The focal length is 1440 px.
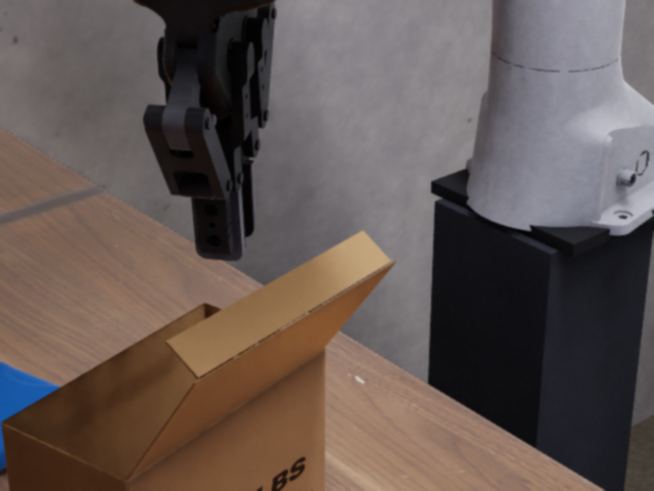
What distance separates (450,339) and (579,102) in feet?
0.890

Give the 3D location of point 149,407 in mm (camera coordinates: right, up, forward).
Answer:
(-99, -90, 801)

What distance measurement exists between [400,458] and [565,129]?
38.5 cm

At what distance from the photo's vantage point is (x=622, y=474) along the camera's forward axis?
1.415m

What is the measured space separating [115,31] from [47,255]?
0.419 meters

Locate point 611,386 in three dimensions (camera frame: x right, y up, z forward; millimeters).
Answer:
(266, -131, 1344)

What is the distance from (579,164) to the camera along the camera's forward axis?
3.972 feet

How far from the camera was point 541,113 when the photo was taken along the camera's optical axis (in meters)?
1.200

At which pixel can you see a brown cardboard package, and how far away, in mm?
(234, 407), 713 mm

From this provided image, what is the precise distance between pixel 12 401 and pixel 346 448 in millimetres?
224

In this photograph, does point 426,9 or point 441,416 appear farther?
point 426,9

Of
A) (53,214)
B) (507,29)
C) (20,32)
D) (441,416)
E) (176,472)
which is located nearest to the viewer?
(176,472)

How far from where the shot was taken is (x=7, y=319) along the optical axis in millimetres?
1104

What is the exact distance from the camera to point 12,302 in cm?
112.9

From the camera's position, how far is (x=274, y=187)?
1.776m

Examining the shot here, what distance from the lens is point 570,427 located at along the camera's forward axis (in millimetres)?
1322

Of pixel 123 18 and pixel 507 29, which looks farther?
pixel 123 18

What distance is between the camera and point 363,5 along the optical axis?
176.5 centimetres
